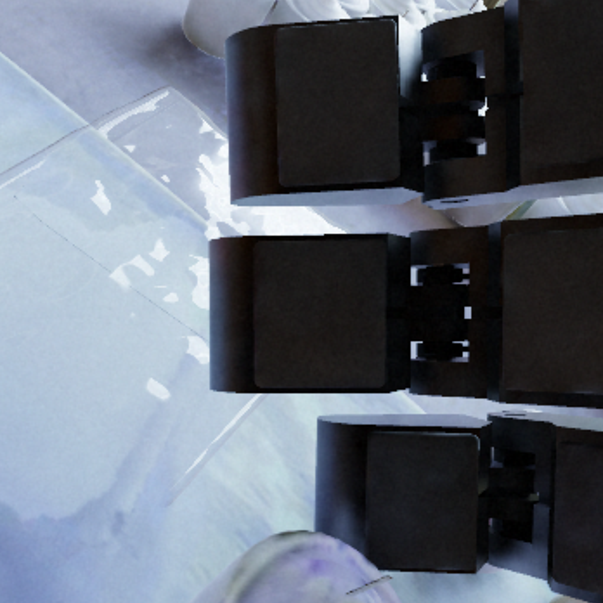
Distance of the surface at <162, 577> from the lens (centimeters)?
17.7 cm or so.

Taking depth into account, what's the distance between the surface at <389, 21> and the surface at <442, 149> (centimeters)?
Straight line: 2.4 cm.

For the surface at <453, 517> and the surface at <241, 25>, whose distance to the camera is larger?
The surface at <241, 25>, by depth.

